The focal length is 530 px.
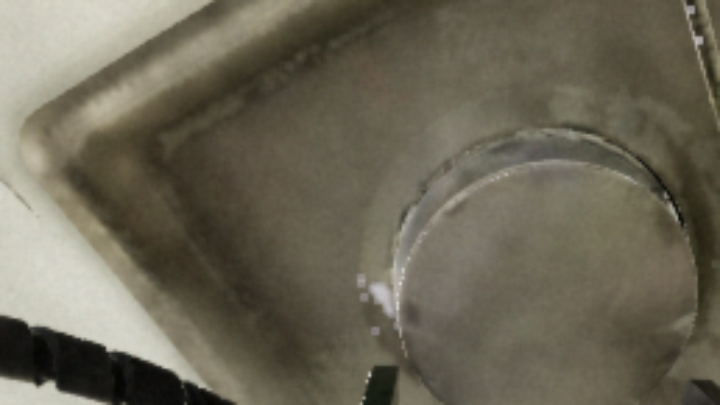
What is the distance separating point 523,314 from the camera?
140 mm

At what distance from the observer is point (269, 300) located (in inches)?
7.45

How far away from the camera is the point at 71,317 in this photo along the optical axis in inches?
6.88

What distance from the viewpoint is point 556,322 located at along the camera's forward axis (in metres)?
0.139

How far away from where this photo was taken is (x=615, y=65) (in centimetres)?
15.4

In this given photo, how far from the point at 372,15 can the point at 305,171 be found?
0.049 meters

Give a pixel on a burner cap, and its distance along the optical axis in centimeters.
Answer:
[514,333], 14.2 centimeters

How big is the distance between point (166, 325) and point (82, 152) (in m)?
0.053

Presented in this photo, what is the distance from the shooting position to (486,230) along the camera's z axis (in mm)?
138

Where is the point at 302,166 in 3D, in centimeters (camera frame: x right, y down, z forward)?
(-1.4, -0.8, 17.7)

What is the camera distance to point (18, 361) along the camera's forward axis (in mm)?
101

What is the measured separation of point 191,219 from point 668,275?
0.148 m

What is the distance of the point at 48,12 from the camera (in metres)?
0.147

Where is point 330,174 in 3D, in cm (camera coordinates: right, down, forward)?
(-0.6, -0.6, 17.6)
